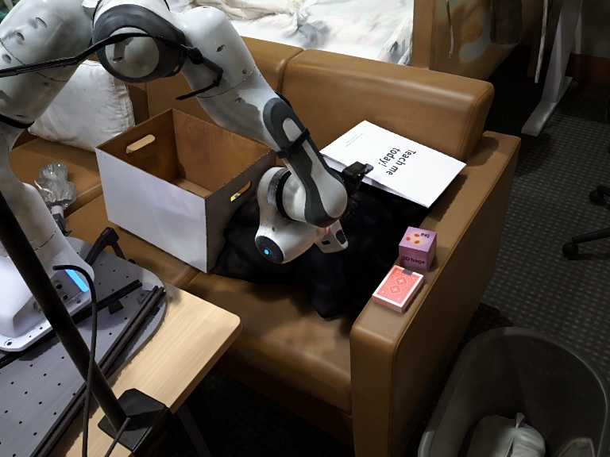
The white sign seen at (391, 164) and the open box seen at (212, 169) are 2.2 ft apart.
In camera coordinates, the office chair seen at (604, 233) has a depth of 6.4 ft.
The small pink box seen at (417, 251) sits 3.5 ft from the camera.
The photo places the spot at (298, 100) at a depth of 5.1 ft.
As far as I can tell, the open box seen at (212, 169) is 5.7 ft from the camera.
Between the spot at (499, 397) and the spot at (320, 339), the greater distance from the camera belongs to the spot at (499, 397).
